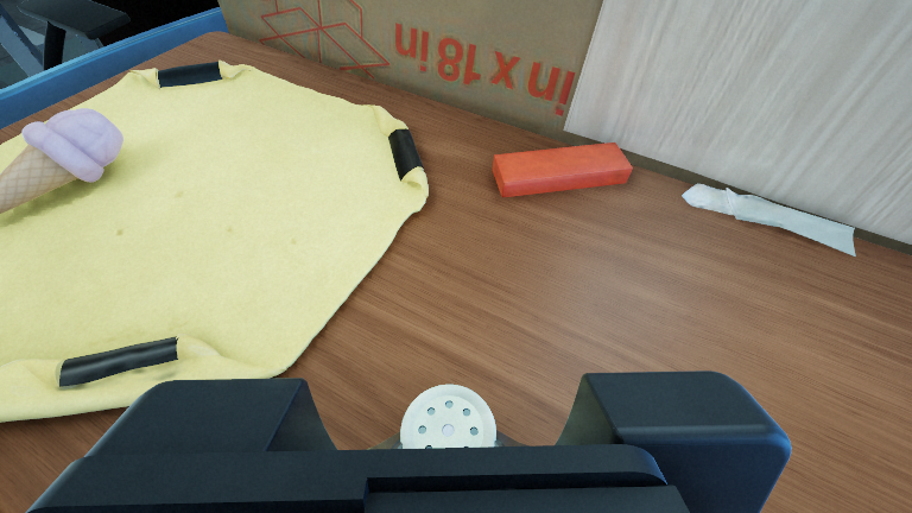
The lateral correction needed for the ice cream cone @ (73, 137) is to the left.
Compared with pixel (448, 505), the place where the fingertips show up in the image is higher.
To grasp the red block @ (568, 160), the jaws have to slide right.
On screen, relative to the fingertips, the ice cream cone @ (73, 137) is higher.
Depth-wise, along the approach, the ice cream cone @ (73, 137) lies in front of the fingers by 146 mm.
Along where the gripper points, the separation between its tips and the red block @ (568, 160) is 158 mm.
